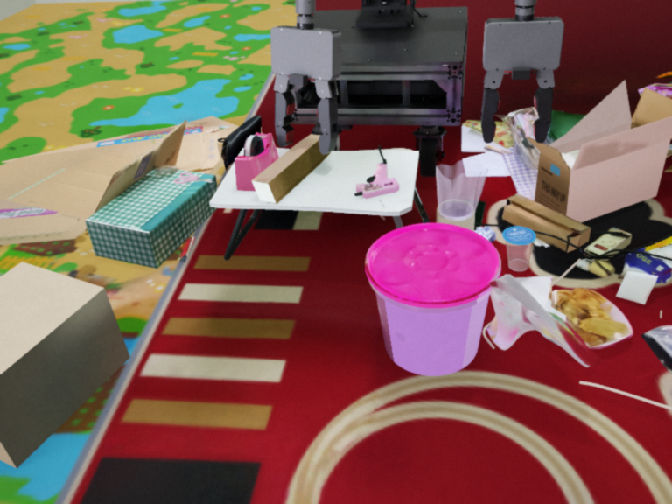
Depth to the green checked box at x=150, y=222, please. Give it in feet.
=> 5.7 feet
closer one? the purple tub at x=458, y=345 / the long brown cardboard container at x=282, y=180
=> The purple tub
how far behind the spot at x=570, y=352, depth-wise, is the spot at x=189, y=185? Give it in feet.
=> 2.3 feet
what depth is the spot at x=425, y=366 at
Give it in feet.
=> 4.4 feet
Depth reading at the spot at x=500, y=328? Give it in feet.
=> 4.1 feet
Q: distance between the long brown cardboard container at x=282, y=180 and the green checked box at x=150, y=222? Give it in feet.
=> 1.3 feet
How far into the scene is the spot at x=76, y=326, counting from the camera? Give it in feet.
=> 4.3 feet
